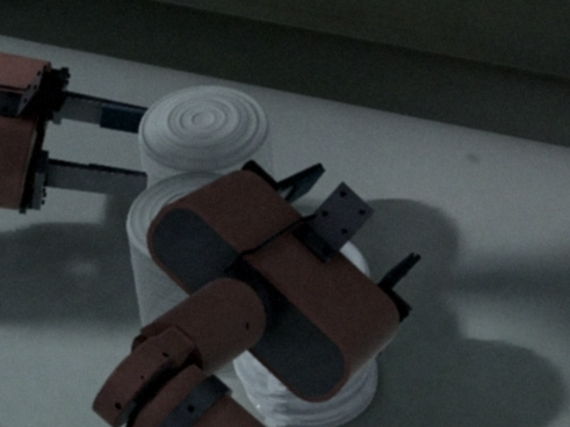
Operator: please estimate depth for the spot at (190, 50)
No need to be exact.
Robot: ~167 centimetres.
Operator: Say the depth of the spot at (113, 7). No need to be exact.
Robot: ~167 centimetres.
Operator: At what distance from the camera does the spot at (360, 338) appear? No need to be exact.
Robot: ~113 centimetres.
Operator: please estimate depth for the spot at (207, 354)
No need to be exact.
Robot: ~104 centimetres.
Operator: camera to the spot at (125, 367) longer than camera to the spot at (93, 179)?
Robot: No.
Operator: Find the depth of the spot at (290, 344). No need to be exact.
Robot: ~112 centimetres.
